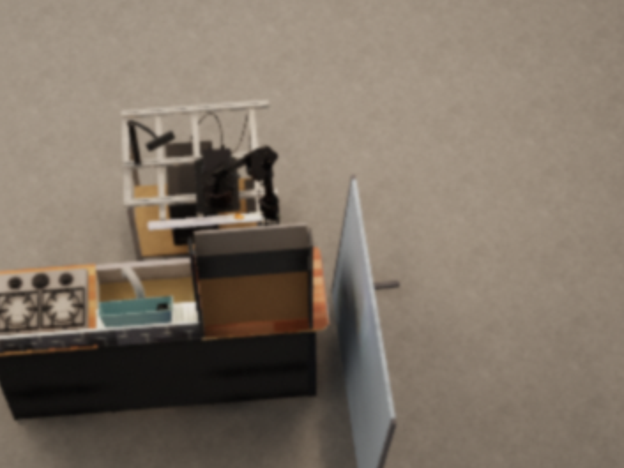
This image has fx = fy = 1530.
Can you tell me whether the teal plastic bin at (124, 318) or the spot at pixel (564, 226) is closer to the camera? teal plastic bin at (124, 318)
what is distance of the spot at pixel (250, 428) to the camera
(in feet) Digits only. 16.7
closest to cam between the spot at pixel (188, 203) and the spot at pixel (159, 64)? spot at pixel (188, 203)
What's the z-distance of the spot at pixel (202, 401) from the camera? (in feet) Digits only. 16.7
